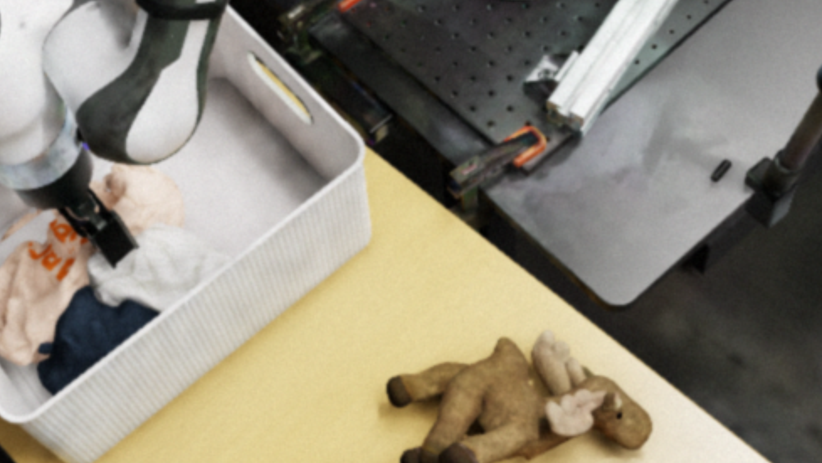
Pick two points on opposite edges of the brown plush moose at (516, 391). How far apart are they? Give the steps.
True size ~ 10.9 cm
Endpoints: (507, 337), (528, 461)
Size in the image = sqrt((528 - 507)**2 + (461 - 337)**2) = 126 px
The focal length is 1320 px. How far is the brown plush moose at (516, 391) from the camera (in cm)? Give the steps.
Depth = focal length * true size / size in the image = 1320 * 10.9 / 126 = 114.2 cm
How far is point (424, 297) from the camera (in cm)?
125.1
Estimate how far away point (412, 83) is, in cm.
136.1
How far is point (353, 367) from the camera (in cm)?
122.7
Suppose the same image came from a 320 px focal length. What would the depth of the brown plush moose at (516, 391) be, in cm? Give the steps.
Depth = focal length * true size / size in the image = 320 * 10.9 / 126 = 27.7 cm
